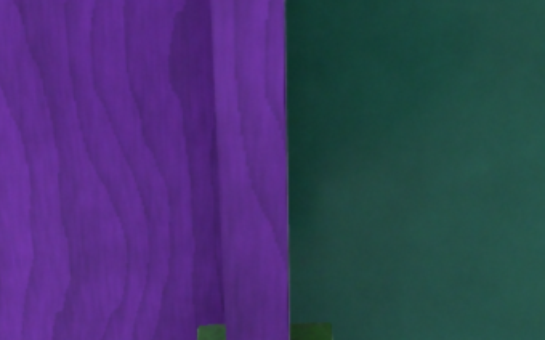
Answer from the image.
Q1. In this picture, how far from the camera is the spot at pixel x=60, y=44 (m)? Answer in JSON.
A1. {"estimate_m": 0.146}

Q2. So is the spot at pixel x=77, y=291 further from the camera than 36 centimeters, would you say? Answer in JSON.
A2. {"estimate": false}

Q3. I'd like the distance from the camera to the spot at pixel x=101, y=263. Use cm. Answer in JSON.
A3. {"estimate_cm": 16.3}

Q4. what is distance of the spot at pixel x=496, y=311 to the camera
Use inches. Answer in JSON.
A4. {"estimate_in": 7.8}

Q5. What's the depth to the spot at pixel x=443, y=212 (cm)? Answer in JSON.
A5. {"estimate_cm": 18.6}

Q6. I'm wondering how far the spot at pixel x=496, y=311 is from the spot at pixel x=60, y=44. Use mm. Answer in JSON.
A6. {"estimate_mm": 103}

